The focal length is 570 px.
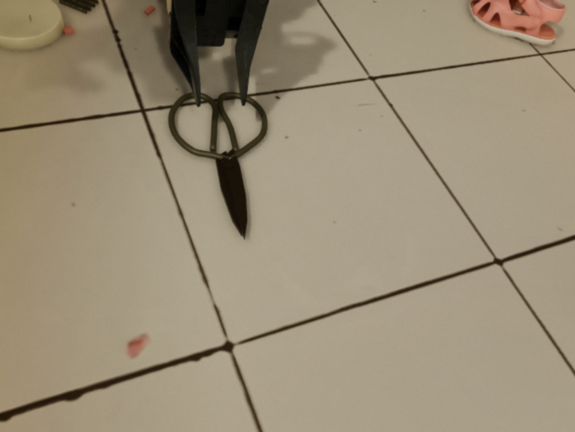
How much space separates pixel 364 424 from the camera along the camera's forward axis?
0.48 meters

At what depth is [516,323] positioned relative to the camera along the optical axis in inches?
22.11

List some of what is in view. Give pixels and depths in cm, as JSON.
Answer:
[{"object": "scissors", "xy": [233, 180], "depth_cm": 60.6}]

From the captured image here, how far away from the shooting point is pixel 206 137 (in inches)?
25.56

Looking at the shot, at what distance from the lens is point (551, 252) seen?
626 mm

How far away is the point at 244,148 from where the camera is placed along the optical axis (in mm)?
637

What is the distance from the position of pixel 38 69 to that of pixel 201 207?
0.27 meters

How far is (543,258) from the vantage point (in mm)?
619

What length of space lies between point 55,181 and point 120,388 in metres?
0.23

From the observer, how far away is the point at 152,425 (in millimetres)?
453

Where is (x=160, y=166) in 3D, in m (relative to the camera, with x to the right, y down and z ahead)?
(-0.134, -0.052, 0.613)

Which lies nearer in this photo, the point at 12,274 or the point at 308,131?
the point at 12,274

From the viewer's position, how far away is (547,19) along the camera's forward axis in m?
0.84

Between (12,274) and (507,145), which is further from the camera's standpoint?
(507,145)

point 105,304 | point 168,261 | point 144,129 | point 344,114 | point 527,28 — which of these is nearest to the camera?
point 105,304

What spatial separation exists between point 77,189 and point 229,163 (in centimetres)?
15.4

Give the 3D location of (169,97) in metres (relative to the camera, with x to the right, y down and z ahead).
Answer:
(-0.138, -0.139, 0.680)

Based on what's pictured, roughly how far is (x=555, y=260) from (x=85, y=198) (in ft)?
1.65
